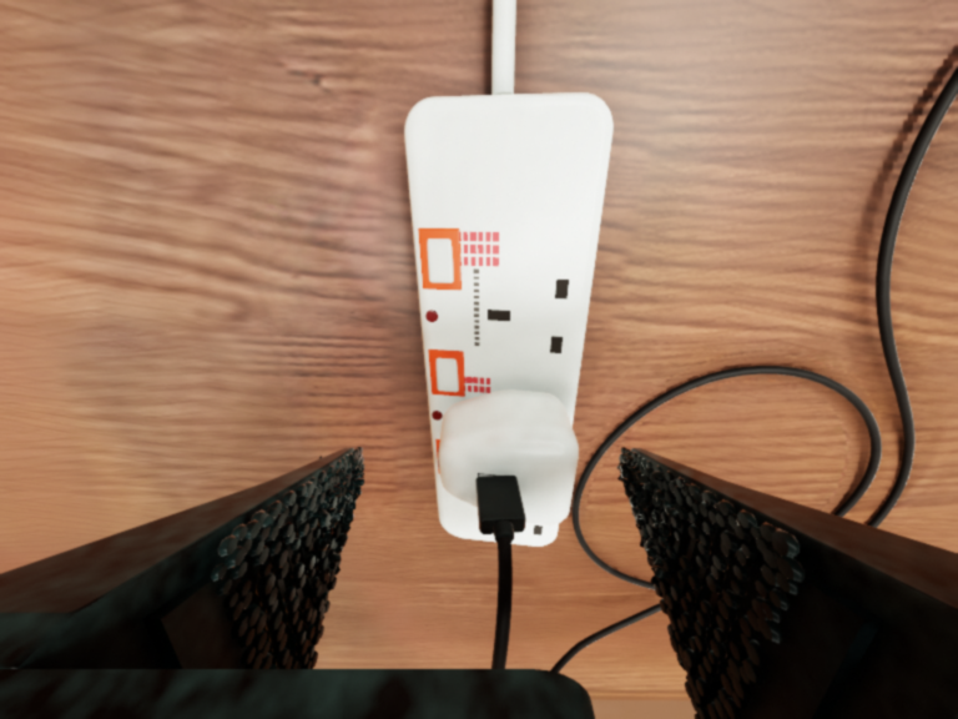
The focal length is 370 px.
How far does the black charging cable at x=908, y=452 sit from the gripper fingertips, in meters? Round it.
0.25 m away.
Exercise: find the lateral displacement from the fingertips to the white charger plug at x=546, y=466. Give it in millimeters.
Estimate: 19 mm right.
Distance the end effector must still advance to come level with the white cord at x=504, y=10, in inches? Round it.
Approx. 2 in.
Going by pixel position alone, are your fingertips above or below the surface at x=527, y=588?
The fingertips appear above the surface at x=527, y=588 in the photo.
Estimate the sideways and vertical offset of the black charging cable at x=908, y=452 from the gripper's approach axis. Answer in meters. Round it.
Move 0.23 m right and 0.05 m down.
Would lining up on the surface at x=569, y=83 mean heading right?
yes
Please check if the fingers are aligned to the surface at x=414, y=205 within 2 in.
no
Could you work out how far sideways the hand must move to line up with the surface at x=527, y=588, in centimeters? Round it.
About 3 cm right, I think.
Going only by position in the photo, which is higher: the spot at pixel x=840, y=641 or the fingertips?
The fingertips are higher in the photo.
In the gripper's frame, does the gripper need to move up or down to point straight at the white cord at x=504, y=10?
You'd move up.
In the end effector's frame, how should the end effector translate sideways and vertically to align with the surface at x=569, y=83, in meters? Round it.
Move 0.03 m right and 0.11 m up.
